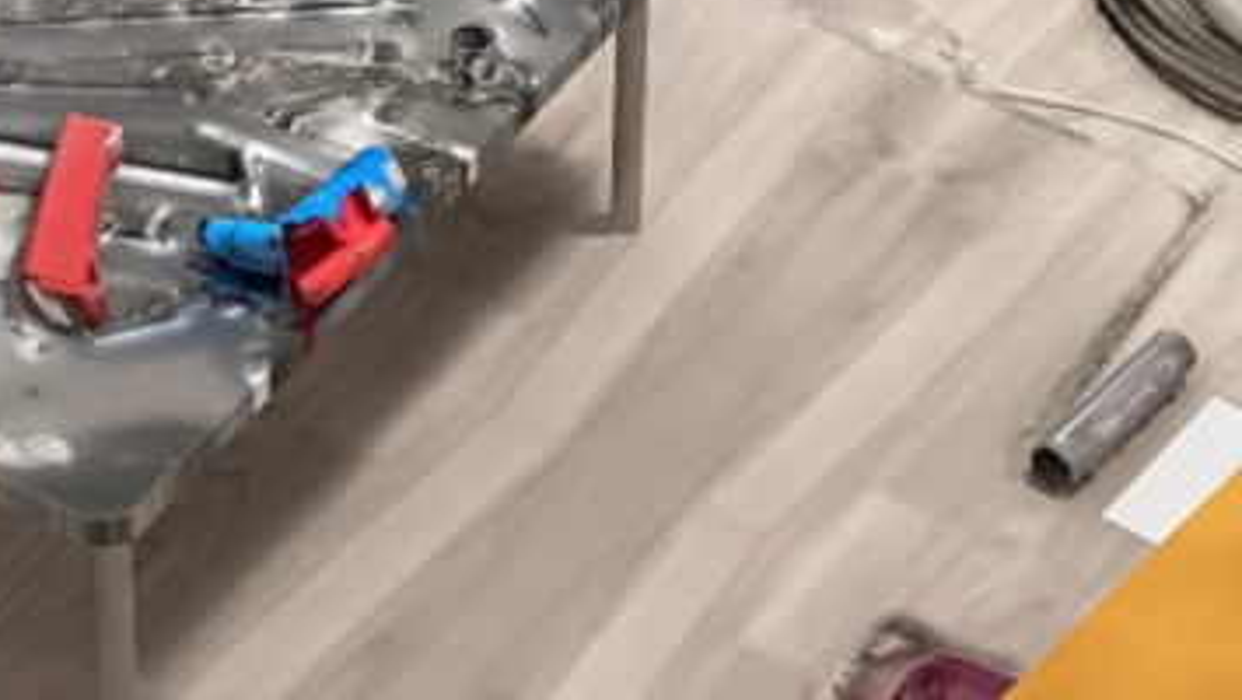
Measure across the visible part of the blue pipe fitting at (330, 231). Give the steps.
Physical size ~ 8.2 cm
Edges: (245, 269), (405, 199)
Apparent size = sqrt((405 - 245)**2 + (269 - 199)**2) = 175 px
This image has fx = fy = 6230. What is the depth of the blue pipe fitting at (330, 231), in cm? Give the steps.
Distance from the camera = focal length * physical size / apparent size = 6230 * 8.2 / 175 = 291.9 cm
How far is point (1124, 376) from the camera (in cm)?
305.5
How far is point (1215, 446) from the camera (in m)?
3.051
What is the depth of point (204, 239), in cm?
279.0
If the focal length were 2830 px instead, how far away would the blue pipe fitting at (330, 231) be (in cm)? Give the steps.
Distance from the camera = focal length * physical size / apparent size = 2830 * 8.2 / 175 = 132.6 cm
